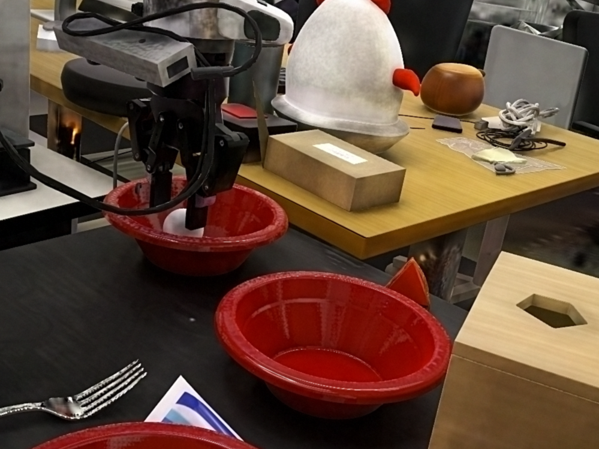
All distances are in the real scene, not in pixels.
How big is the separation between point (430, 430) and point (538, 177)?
0.636 meters

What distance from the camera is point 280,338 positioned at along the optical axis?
0.609 metres

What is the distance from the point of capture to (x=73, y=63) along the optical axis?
1131mm

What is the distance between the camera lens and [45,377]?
536 millimetres

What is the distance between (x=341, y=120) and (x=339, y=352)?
0.458 meters

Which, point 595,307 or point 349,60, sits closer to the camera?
point 595,307

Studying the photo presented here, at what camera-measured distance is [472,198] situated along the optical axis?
95.7 cm

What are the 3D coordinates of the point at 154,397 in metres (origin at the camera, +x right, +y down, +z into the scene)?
(-0.101, 0.121, 0.533)

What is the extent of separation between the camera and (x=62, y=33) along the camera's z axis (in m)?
0.629

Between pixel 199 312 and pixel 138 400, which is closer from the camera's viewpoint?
pixel 138 400

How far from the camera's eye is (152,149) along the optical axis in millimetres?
715

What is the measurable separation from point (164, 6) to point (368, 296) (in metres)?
0.291

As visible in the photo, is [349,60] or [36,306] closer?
[36,306]

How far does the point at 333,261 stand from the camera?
2.583ft

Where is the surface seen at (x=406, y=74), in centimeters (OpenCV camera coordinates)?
(13.8, -19.5, 98.7)

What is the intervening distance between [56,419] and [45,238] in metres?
0.691

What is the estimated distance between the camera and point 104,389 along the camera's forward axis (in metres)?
0.516
